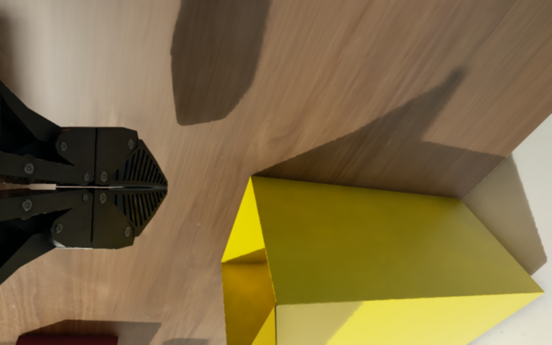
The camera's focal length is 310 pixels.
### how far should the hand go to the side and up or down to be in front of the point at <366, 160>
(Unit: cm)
Right 17.0 cm; up 2.7 cm.

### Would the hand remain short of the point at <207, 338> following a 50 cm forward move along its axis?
Nope.

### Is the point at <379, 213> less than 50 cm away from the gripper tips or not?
Yep.

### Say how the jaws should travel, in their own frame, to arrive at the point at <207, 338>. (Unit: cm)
Left 3.4 cm; down 23.7 cm; forward 29.3 cm.

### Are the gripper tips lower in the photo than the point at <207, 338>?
Nope.

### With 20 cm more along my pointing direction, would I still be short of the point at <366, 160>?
Nope.

